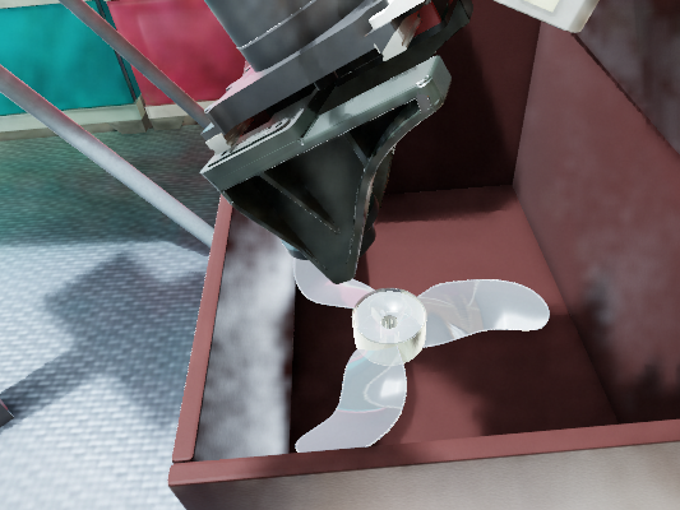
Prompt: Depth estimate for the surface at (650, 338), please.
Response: Roughly 49.5 cm

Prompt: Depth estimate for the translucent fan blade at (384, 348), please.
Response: Roughly 62.5 cm

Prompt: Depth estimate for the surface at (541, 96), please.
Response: Roughly 72.2 cm

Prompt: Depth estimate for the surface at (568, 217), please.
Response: Roughly 66.5 cm

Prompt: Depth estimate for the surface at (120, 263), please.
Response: Roughly 84.7 cm

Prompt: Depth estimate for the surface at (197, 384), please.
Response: Roughly 31.0 cm

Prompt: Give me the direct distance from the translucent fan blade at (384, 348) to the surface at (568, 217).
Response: Roughly 28.0 cm

